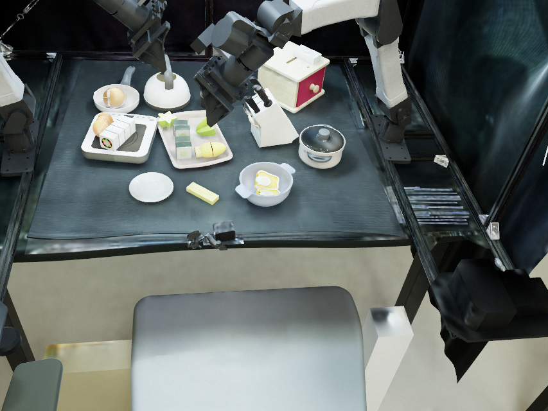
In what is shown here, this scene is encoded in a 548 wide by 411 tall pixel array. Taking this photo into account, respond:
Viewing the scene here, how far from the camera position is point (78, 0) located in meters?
1.56

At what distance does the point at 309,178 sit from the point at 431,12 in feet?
2.18

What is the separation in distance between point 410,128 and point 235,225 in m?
0.63

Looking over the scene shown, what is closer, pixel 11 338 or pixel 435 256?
pixel 11 338

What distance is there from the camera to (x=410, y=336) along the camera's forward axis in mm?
1376

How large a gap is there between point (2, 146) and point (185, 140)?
1.436 feet

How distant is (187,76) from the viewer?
164.9 centimetres

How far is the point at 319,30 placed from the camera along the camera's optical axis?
5.623 ft

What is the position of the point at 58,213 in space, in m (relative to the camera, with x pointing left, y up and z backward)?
(0.466, -0.017, -1.213)

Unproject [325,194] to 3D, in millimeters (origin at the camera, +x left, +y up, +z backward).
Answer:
(-122, 25, -1334)

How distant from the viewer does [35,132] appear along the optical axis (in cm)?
137.0

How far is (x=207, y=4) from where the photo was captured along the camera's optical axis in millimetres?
1585

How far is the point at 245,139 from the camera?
145.8 cm

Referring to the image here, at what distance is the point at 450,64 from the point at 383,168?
0.40 meters

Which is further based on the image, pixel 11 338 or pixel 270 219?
pixel 270 219

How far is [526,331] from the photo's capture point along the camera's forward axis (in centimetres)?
106.9

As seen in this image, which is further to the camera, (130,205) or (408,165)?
(408,165)

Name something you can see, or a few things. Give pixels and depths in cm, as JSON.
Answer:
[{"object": "white rectangular block", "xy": [311, 54], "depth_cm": 154.3}, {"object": "blue pot", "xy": [248, 185], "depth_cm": 131.4}, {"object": "smoked pot lid", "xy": [324, 137], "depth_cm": 137.5}, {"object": "white round plate", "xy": [148, 192], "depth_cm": 127.9}, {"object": "yellow block", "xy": [193, 189], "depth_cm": 129.0}, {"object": "white kettle", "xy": [165, 87], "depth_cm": 147.8}]
